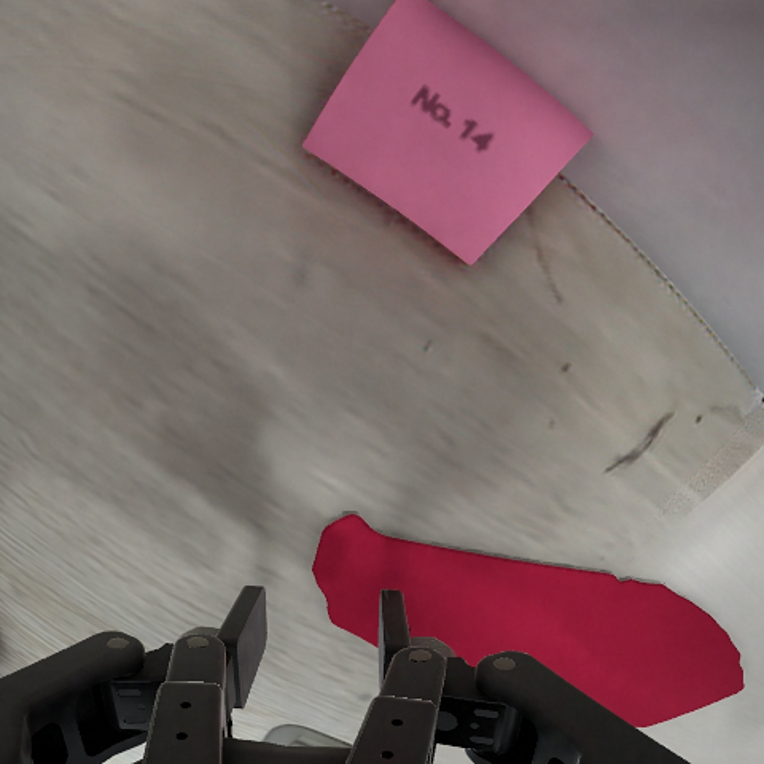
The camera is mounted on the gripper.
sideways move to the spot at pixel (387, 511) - right 20 mm
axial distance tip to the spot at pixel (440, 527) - 14 mm
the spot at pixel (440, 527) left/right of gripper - right
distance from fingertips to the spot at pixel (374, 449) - 55 mm
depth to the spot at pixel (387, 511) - 162 mm
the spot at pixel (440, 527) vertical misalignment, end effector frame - up 25 mm
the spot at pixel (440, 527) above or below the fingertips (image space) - above
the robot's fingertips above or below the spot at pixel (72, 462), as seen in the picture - below
